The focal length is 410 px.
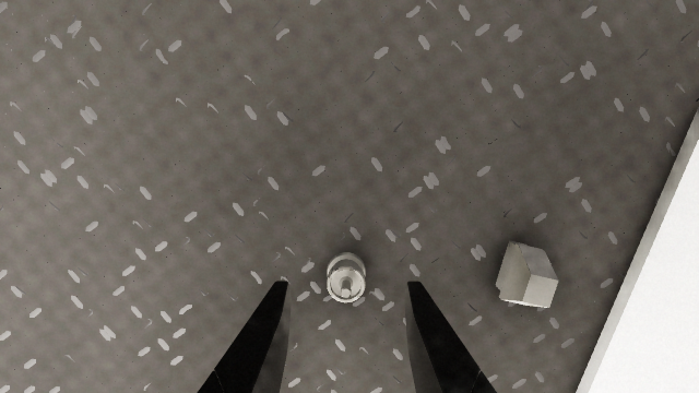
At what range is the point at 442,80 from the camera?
0.481ft

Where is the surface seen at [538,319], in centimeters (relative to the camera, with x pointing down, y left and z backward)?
(4.9, -7.5, -16.4)

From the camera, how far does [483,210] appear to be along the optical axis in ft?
0.51

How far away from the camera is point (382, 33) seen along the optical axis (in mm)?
143

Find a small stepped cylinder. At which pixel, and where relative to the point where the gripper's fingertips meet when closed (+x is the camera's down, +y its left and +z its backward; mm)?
(348,286), offset (1, 0, -10)

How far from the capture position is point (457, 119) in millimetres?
149

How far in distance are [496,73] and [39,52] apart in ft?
0.53

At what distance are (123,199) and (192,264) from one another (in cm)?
3.5

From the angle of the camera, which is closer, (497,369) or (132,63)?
(132,63)

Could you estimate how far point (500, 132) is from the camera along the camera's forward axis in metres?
0.15

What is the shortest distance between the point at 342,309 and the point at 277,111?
0.260 feet

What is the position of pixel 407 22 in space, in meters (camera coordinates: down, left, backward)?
(-0.060, -0.020, -0.143)

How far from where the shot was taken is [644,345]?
0.16 metres

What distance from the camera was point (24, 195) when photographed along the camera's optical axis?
0.15m

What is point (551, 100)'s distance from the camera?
14.8 centimetres

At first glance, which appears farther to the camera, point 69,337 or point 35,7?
point 69,337

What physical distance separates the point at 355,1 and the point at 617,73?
0.316 feet
